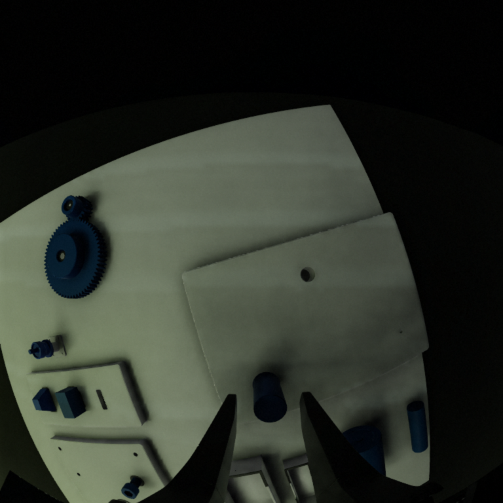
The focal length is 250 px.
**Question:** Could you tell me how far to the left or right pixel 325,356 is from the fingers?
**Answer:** right by 3.7 cm

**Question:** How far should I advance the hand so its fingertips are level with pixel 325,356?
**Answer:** roughly 3.2 cm

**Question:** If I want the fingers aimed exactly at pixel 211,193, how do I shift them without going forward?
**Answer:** left by 3.7 cm, then up by 8.2 cm

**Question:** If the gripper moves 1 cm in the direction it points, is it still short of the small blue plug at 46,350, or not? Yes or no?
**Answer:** yes

